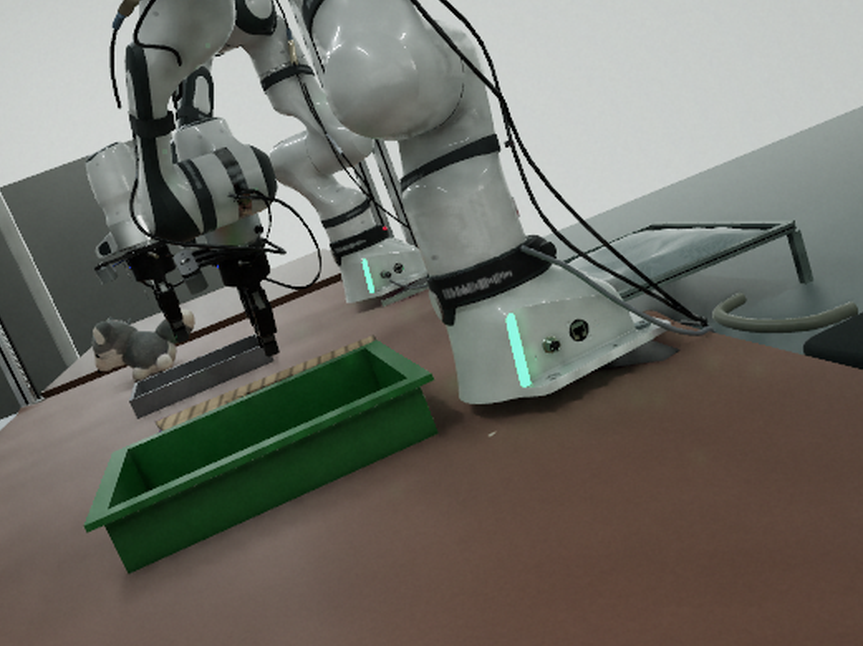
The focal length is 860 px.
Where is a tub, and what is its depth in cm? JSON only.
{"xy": [260, 429], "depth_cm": 112.3}
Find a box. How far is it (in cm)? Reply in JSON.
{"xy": [173, 393], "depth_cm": 165.9}
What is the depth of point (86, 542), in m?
1.010
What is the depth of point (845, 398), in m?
0.652
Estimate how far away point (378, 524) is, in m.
0.748
